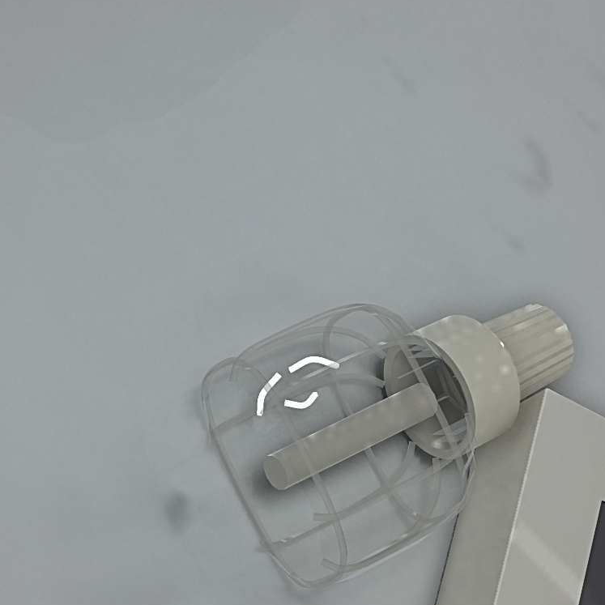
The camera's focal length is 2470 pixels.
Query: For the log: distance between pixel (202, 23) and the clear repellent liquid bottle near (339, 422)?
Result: 0.095 m
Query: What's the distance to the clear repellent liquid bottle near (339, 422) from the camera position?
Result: 0.440 m
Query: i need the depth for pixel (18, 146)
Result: 0.461 m
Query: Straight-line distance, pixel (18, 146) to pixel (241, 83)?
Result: 0.052 m
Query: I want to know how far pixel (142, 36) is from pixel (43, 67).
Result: 0.024 m
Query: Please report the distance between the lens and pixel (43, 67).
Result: 0.469 m
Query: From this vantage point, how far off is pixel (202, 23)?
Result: 0.491 m
